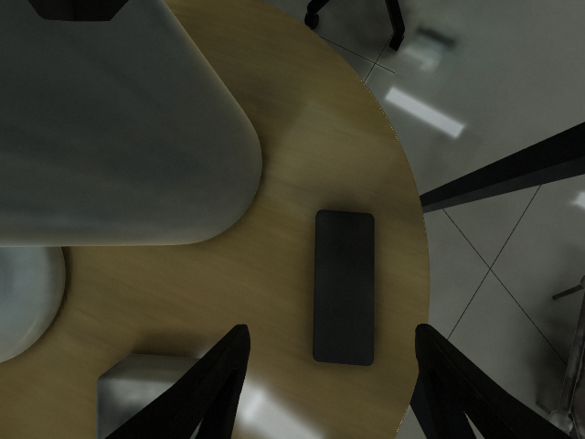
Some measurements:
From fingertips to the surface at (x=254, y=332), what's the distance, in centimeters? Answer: 11.7 cm
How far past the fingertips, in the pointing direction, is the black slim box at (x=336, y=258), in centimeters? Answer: 7.7 cm
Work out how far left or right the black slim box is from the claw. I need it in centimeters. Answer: 0.8 cm to the right
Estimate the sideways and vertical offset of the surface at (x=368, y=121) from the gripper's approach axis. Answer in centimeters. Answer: 3.7 cm to the right, then 8.5 cm up
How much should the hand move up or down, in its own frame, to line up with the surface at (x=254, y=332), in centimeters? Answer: 8.1 cm down
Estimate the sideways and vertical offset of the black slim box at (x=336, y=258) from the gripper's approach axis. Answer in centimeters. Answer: 0.8 cm to the right, then 1.4 cm down
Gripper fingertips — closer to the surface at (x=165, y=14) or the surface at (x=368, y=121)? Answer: the surface at (x=165, y=14)
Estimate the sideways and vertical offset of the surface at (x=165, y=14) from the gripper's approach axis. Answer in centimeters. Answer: 6.9 cm to the left, then 12.5 cm up
